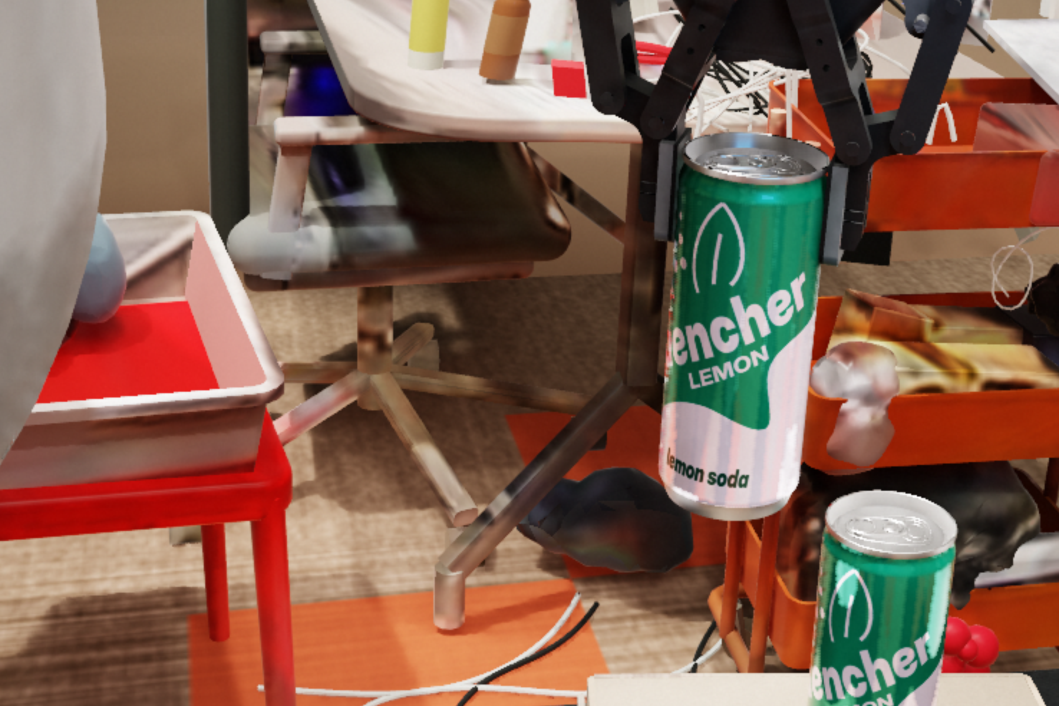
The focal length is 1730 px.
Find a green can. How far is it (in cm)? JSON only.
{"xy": [736, 347], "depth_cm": 59.8}
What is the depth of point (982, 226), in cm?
176.1
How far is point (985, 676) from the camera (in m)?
0.814
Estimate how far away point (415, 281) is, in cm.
234.5
